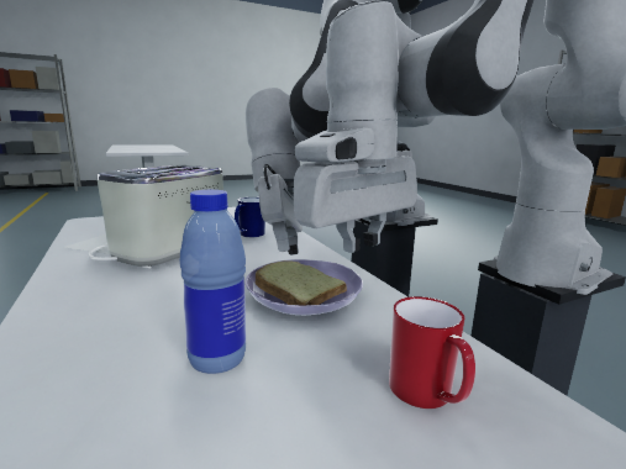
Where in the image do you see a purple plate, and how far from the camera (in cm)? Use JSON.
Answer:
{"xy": [351, 279], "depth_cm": 66.2}

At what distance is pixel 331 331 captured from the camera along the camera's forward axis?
0.534 metres

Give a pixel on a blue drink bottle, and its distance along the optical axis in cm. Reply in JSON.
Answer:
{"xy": [206, 267], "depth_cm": 39.3}

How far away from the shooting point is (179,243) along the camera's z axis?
2.592 feet

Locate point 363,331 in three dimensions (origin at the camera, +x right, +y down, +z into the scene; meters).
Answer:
(0.073, 0.140, 0.535)

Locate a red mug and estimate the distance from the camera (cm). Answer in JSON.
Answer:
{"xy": [427, 356], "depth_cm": 36.8}

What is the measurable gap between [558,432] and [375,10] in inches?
18.67

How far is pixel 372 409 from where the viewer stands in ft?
1.273

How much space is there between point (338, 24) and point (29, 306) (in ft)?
2.035

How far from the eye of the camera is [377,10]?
1.320ft

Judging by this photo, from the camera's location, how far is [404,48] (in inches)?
17.86

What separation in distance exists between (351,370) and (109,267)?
0.563 m

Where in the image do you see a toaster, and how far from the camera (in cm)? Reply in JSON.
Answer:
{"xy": [157, 199], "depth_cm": 72.2}

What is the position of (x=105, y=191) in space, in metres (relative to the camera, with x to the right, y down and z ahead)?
(-0.411, -0.084, 0.727)

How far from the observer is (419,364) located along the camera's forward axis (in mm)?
374

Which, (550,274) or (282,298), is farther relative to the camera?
(550,274)

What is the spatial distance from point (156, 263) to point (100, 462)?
0.477 meters

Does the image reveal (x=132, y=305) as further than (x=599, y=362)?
No

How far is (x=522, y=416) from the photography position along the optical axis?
0.383m

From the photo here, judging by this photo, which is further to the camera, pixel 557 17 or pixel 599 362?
pixel 599 362

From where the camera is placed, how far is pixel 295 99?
0.566 metres
